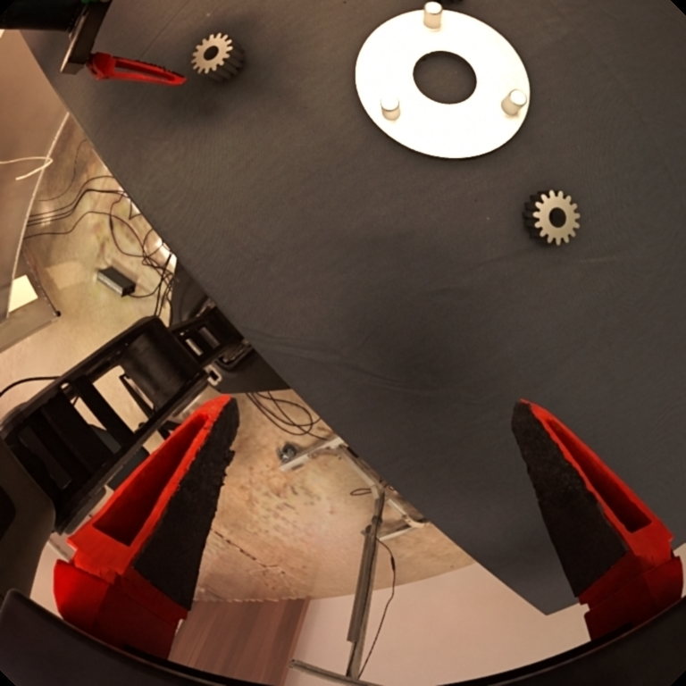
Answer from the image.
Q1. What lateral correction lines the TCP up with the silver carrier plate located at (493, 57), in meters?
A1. 0.100 m to the right

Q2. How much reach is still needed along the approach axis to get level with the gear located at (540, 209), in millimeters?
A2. Around 145 mm

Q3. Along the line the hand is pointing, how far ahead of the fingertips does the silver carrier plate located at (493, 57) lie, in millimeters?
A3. Around 177 mm

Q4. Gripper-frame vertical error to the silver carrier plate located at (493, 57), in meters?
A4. 0.185 m up

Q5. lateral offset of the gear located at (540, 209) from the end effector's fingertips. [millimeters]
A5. 129 mm to the right

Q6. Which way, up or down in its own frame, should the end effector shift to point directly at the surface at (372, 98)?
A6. Up

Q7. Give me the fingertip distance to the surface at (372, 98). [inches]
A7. Around 9.2 in

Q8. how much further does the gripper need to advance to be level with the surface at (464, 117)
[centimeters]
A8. Around 17.7 cm

